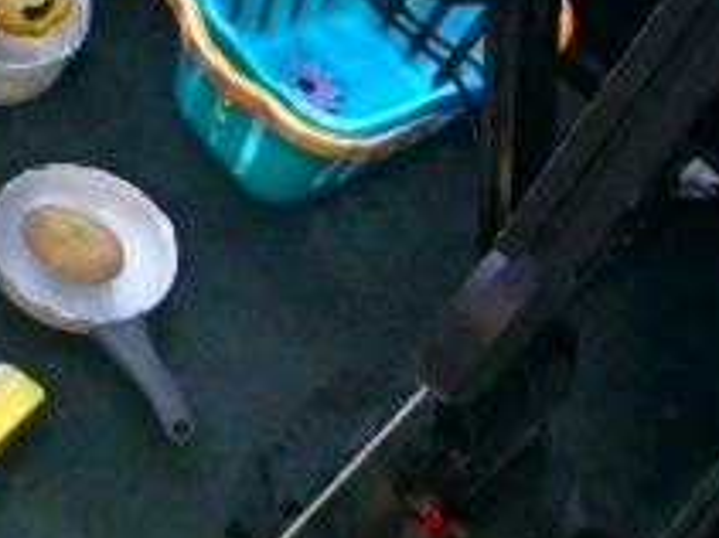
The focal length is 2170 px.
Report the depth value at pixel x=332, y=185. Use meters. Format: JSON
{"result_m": 1.48}

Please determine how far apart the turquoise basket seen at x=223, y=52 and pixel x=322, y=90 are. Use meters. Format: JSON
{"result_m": 0.17}

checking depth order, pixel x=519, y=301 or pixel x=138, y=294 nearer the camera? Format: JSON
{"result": "pixel x=519, y=301"}

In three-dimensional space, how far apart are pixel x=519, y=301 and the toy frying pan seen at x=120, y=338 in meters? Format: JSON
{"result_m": 0.81}

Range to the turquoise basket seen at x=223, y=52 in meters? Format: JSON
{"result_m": 1.36}

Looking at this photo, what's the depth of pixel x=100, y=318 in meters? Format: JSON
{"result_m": 1.35}

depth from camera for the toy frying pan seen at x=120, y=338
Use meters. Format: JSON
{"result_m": 1.31}

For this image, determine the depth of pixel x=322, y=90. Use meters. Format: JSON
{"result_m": 1.51}

